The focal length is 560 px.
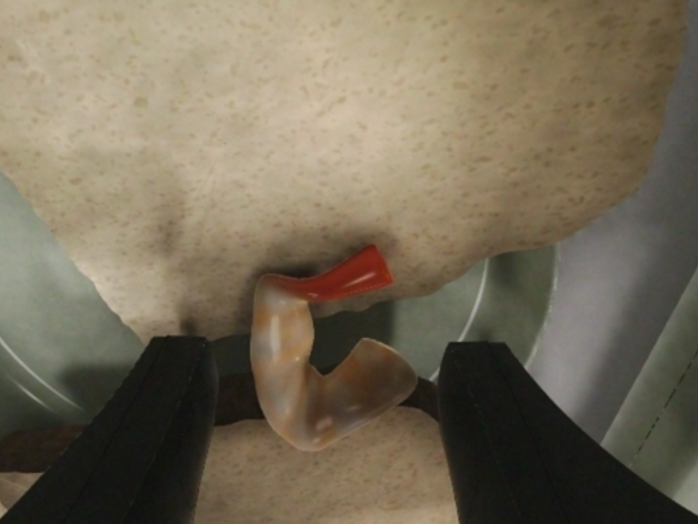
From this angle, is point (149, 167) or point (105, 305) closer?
point (149, 167)

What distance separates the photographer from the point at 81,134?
11.1cm

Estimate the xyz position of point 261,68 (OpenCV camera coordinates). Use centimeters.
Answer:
(-1.6, -3.4, 9.9)

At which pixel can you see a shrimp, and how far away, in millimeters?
(288,337), 130 millimeters

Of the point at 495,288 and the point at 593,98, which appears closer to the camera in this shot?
the point at 593,98

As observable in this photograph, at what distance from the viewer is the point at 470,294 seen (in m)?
0.17

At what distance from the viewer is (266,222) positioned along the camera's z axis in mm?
122

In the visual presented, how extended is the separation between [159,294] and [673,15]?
12.1 cm

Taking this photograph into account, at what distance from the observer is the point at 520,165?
0.11 metres

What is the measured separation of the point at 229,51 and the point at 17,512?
3.32 inches

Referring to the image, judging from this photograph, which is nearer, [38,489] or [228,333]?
[38,489]

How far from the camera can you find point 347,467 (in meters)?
0.15

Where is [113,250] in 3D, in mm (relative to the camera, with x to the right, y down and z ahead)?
(-56, -3, 131)

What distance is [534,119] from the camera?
10.1cm

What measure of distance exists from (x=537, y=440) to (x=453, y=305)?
7.4 cm

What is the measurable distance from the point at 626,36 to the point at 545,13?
0.046ft

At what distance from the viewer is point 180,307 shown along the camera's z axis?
14.2 centimetres

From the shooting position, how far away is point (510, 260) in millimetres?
155
